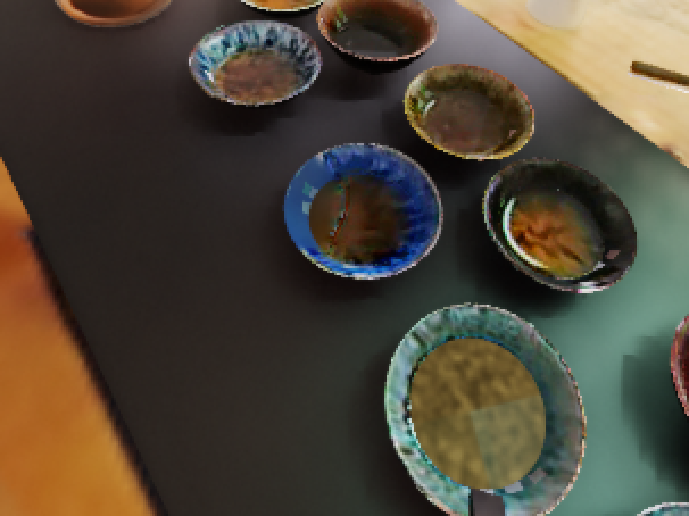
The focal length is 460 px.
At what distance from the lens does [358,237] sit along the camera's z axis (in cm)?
25.0

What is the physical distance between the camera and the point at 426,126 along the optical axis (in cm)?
28.6

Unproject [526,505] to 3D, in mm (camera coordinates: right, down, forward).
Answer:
(72, 91, 193)

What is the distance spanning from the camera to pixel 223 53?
1.016 feet

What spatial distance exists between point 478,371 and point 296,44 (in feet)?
0.80

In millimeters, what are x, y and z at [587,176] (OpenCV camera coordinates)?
(146, -52, 257)

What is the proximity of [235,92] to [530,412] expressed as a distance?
24.9 centimetres

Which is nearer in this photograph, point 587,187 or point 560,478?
point 560,478

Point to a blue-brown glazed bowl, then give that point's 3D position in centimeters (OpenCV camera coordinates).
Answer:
[260,48], at (-5.9, -15.3, 31.4)

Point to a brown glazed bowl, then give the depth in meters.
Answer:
(396, 30), 0.319 meters

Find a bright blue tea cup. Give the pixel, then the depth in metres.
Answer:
(358, 214), 0.256 metres

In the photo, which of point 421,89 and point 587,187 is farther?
point 421,89

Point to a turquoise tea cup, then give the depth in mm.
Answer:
(462, 423), 212 mm

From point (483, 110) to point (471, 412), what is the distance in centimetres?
18.9

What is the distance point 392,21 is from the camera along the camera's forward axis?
1.063ft

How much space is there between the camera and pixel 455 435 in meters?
0.21

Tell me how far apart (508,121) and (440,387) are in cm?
17.8

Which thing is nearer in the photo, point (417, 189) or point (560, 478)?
point (560, 478)

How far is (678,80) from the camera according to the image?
267 mm

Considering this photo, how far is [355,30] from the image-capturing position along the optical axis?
318mm

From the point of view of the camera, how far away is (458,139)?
281 millimetres
